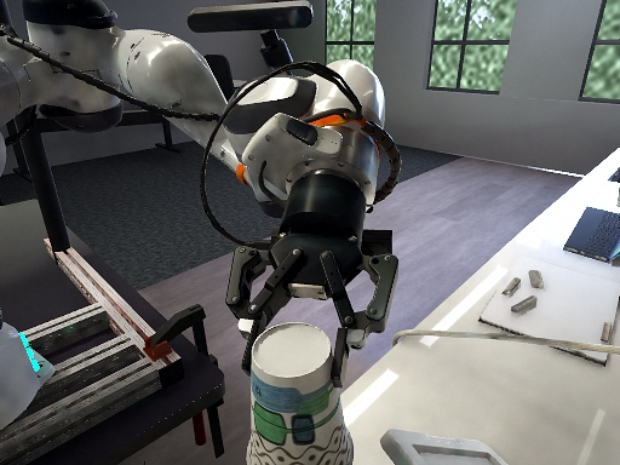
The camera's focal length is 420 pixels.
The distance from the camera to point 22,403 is 53.0 centimetres.
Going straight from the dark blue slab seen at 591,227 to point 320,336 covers 112.5 centimetres.
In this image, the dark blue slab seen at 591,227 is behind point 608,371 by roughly 47.9 centimetres.
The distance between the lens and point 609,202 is 135.1 centimetres.
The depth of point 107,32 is 62.0 centimetres.
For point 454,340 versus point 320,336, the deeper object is point 454,340.
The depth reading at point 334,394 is 30.2 centimetres.
